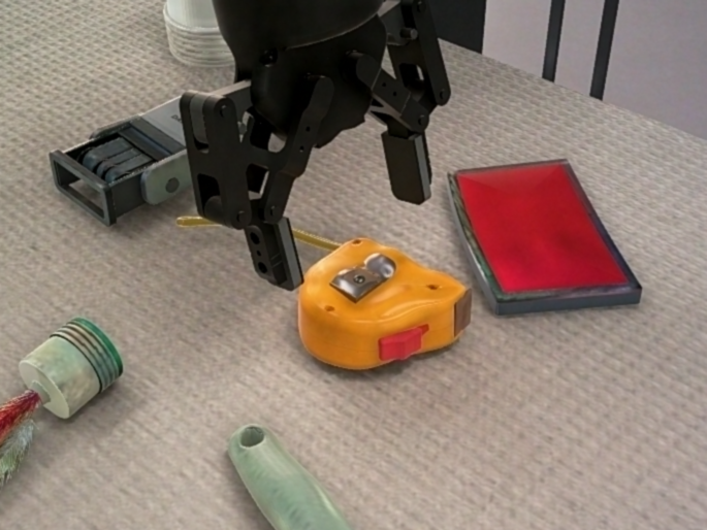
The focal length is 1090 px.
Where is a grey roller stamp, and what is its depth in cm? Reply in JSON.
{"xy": [121, 155], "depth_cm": 66.6}
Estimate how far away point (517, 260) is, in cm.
59.4
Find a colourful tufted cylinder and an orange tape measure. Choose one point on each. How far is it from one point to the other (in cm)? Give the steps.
Colourful tufted cylinder: at (72, 360), depth: about 51.9 cm
Orange tape measure: at (360, 283), depth: about 54.5 cm
Offset in the image plane: about 14.3 cm
Depth offset = 54.5 - 51.9 = 2.6 cm
Total distance = sqrt(offset in the image plane^2 + depth offset^2) = sqrt(14.3^2 + 2.6^2) = 14.5 cm
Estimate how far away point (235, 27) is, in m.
0.463
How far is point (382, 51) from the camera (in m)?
0.511
